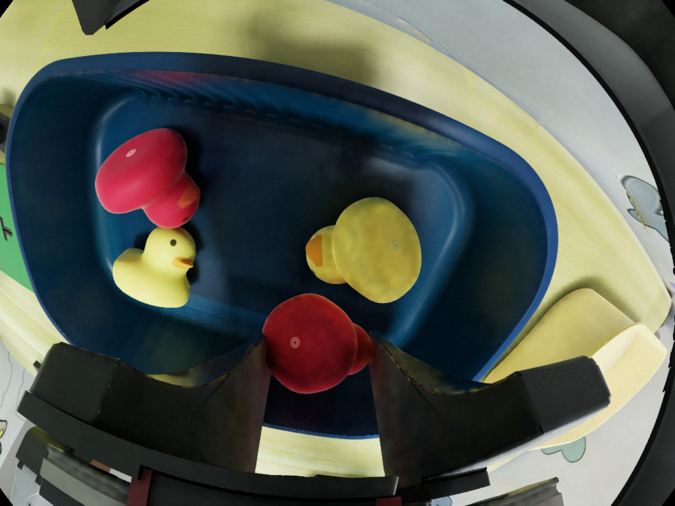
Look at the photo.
**For the spot at pixel [332, 404] and the yellow rubber duck seen at [367, 242], which is farther from the camera? Use a full sentence.**
Seen from the camera, of the spot at pixel [332, 404] and the yellow rubber duck seen at [367, 242] the further one is the spot at pixel [332, 404].

**What's the additional depth of the spot at pixel [630, 371] compared with the spot at pixel [117, 362]? Use a full sentence.**
Depth-wise, the spot at pixel [630, 371] exceeds the spot at pixel [117, 362] by 15.8 cm.

**Could you figure out which of the spot at pixel [470, 140] and the red duck seen at [322, 342] is farther away? Use a full sentence.**
Of the spot at pixel [470, 140] and the red duck seen at [322, 342], the one sitting further away is the red duck seen at [322, 342].

